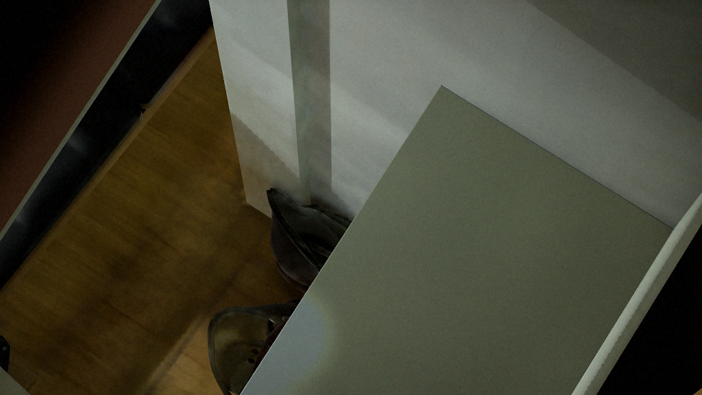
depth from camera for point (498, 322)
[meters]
2.68
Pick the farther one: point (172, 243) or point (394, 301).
point (172, 243)
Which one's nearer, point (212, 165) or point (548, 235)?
point (548, 235)
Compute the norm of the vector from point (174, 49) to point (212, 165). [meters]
0.50
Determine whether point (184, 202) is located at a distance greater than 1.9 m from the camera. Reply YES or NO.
YES
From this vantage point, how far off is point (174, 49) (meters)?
3.71
